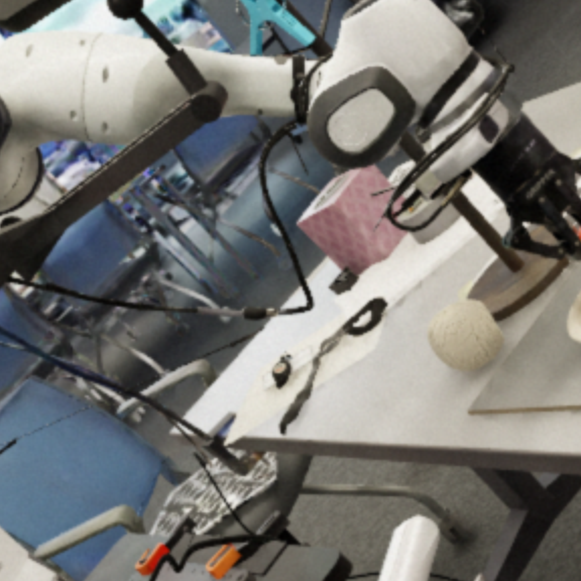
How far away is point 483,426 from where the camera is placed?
139.3 cm

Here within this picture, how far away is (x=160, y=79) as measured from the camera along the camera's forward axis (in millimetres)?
1316

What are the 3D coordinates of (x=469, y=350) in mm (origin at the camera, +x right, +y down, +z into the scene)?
(199, 66, 1490)

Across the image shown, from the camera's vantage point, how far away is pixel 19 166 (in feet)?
4.479

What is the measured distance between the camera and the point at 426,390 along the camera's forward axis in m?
1.583

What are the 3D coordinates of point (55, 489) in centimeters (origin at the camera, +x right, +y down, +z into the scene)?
(-47.3, 40.1, 278.1)

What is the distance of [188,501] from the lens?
2.730 metres

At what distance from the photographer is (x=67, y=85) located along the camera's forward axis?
1.313 metres

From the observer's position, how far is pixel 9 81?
4.354 feet

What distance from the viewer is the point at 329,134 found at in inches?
50.60

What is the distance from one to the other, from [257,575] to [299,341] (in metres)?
0.764

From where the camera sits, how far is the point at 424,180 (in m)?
1.365

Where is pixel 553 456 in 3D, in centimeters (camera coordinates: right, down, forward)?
(24.5, 15.5, 124.3)

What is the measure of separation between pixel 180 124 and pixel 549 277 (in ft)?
1.987
